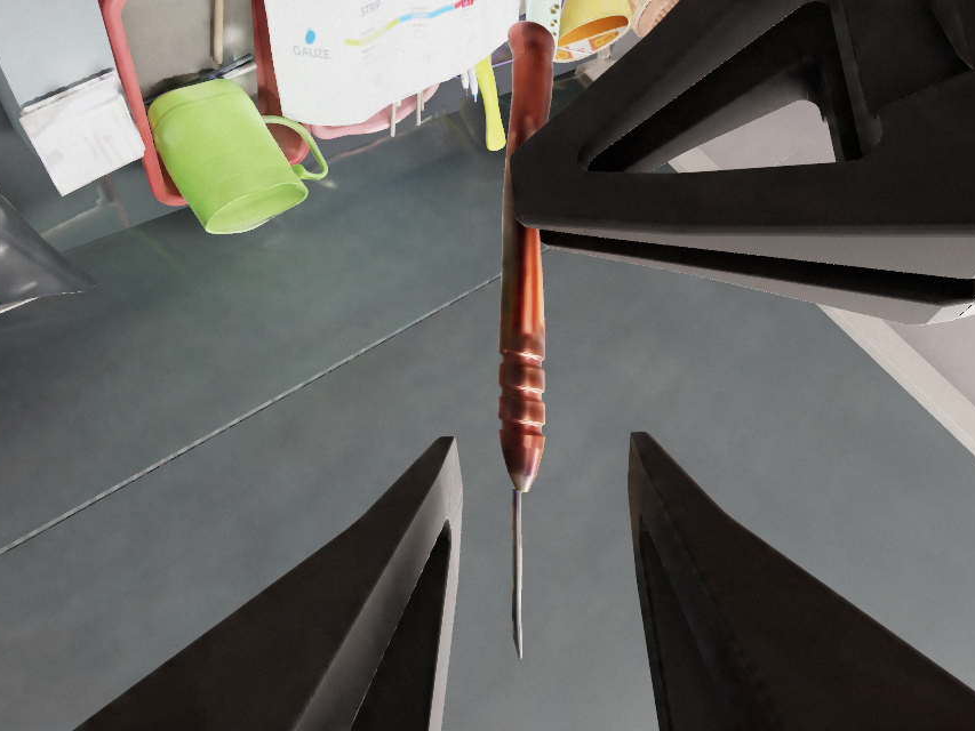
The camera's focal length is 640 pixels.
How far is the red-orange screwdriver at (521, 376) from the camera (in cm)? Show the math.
Real size ≈ 12.2 cm
Edges: (515, 645), (531, 21)
Size in the image = √((531 − 515)² + (645 − 21)²) = 624 px
Depth = focal length × real size / size in the image = 640 × 12.2 / 624 = 12.5 cm
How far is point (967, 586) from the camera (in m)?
0.606
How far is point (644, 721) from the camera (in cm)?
46.6
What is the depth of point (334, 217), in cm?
60.9
